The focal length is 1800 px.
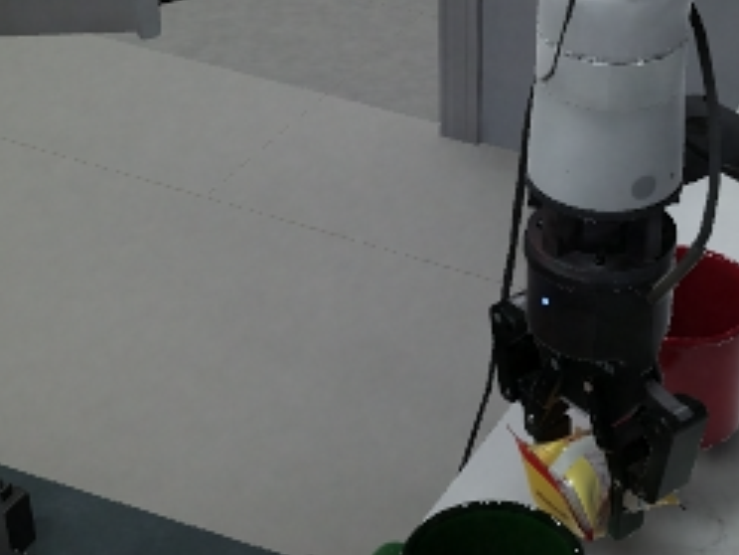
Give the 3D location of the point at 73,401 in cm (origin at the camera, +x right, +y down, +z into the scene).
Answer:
(-32.4, 13.5, 200.9)

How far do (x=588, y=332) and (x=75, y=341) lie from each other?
129.6 centimetres

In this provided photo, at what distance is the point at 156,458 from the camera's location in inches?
75.82

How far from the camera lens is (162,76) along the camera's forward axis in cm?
262.4

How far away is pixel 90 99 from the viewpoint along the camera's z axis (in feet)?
8.431

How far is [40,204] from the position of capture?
234.5cm

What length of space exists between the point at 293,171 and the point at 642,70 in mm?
1611

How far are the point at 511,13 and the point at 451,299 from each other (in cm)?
41.4

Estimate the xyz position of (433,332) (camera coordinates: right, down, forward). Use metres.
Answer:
(0.075, 0.064, 2.093)

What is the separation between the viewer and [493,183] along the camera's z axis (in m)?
2.360

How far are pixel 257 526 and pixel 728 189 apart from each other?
72.2 centimetres

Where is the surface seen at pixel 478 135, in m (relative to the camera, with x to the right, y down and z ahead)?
(0.147, -0.192, 2.433)

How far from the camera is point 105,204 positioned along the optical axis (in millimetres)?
2341

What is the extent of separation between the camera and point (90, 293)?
2.177 meters

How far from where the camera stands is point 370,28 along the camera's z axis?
2.737 metres

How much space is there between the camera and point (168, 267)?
7.281 feet
